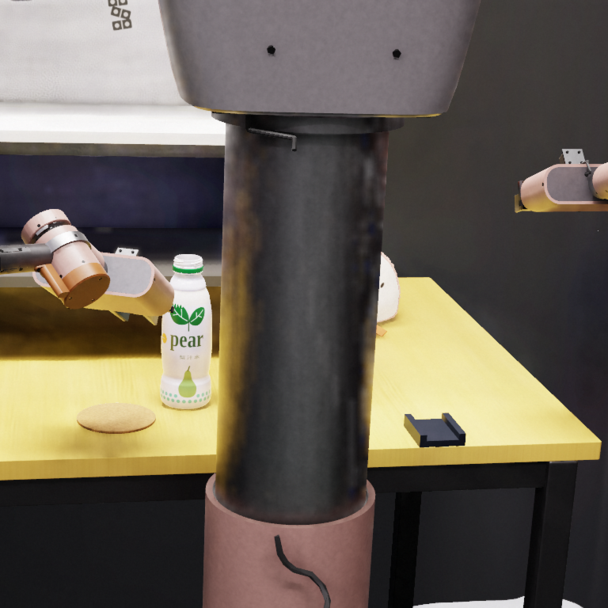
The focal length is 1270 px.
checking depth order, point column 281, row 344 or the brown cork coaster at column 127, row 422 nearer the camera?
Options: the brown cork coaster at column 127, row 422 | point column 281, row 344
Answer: point column 281, row 344
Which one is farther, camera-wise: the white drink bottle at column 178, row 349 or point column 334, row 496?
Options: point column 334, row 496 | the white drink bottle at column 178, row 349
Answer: the white drink bottle at column 178, row 349
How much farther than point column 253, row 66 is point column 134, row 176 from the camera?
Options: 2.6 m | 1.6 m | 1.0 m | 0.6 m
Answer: 1.0 m
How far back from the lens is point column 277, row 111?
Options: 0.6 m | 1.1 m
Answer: 1.1 m
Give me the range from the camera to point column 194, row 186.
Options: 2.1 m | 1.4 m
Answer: 2.1 m
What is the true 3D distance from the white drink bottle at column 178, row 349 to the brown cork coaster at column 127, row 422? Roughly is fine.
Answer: 0.1 m.
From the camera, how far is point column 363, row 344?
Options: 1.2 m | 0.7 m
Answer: 1.2 m
